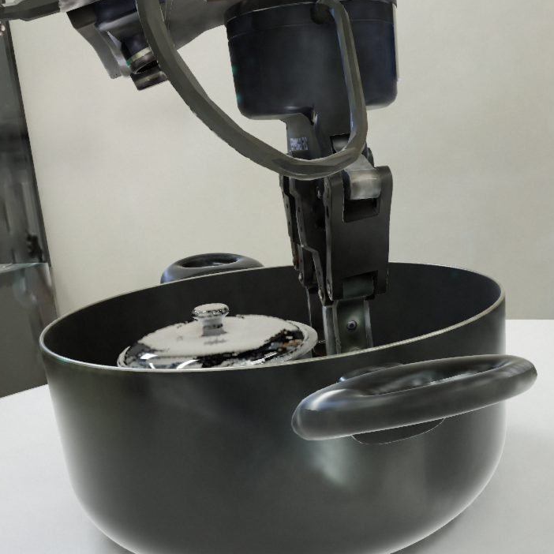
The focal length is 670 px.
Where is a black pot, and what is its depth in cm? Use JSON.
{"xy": [377, 433], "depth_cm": 23.6}
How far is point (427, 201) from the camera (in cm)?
150.9
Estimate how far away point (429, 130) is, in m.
1.471
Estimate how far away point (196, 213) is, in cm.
173.6
